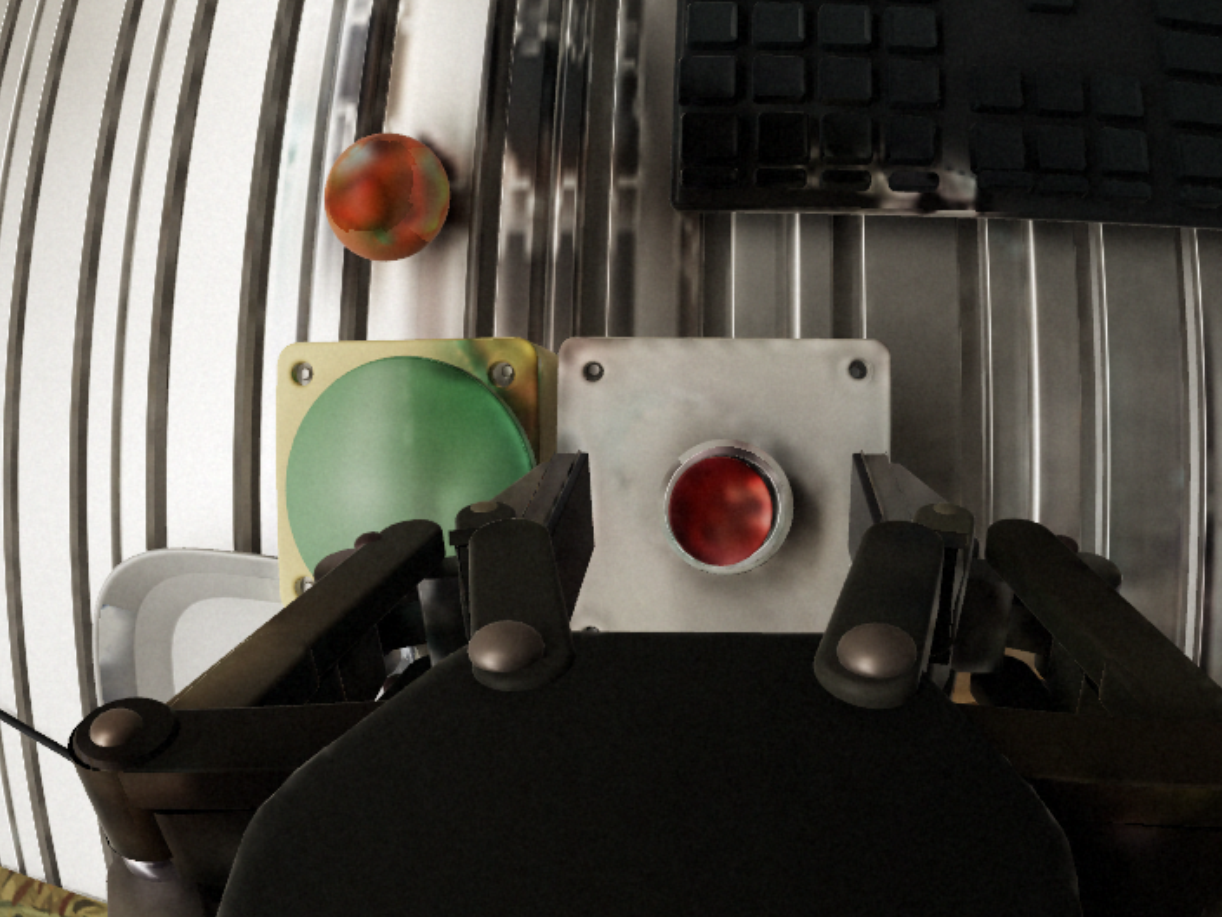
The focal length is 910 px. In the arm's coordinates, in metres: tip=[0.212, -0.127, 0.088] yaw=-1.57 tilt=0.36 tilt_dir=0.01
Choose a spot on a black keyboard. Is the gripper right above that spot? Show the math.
Black keyboard: pixel (919, 11)
Going straight down, the gripper lands at: (722, 482)
Offset right in the image ~ 0.060 m
Offset up in the image ~ 0.139 m
Image right, in the arm's axes = (cos(yaw), sin(yaw)) = (cos(-1.57), sin(-1.57)) = (0.001, -1.000)
Image up, in the arm's axes = (-sin(yaw), cos(yaw)) = (1.000, 0.001)
Move = offset right * image right + offset up * image up = 0.060 * (0.001, -1.000) + 0.139 * (1.000, 0.001) = (0.139, -0.060) m
Target = tip + move = (0.212, -0.127) + (0.139, -0.060) = (0.351, -0.187) m
Length of the move = sqrt(0.139**2 + (-0.060)**2) = 0.151 m
Lined up (within 0.02 m)? 0.151 >= 0.02, so no
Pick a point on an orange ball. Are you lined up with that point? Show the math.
Orange ball: pixel (398, 195)
Going straight down, the gripper lands at: (722, 482)
Offset right in the image ~ -0.095 m
Offset up in the image ~ 0.077 m
Image right, in the arm's axes = (cos(yaw), sin(yaw)) = (cos(-1.57), sin(-1.57)) = (0.001, -1.000)
Image up, in the arm's axes = (-sin(yaw), cos(yaw)) = (1.000, 0.001)
Move = offset right * image right + offset up * image up = -0.095 * (0.001, -1.000) + 0.077 * (1.000, 0.001) = (0.077, 0.095) m
Target = tip + move = (0.212, -0.127) + (0.077, 0.095) = (0.289, -0.032) m
Length of the move = sqrt(0.077**2 + 0.095**2) = 0.122 m
Lined up (within 0.02 m)? 0.122 >= 0.02, so no
